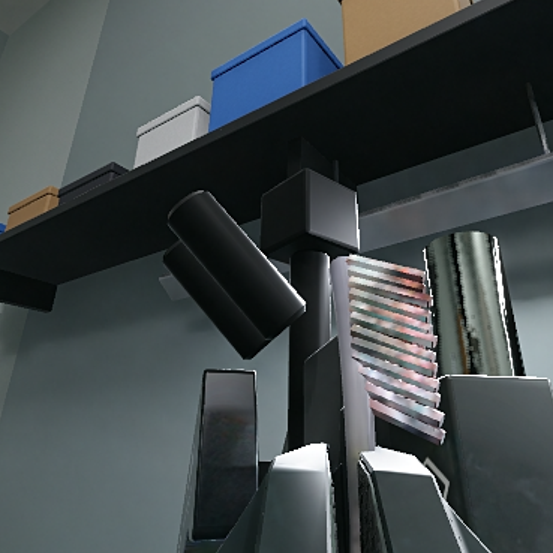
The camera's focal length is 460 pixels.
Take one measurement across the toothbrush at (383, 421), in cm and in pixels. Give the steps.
True size ≈ 1.5 cm
Endpoints: (344, 424), (443, 418)
Size in the image = √((443 - 344)² + (424 - 418)²) = 99 px
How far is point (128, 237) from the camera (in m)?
0.813
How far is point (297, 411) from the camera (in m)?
0.293
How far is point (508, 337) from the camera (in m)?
0.179
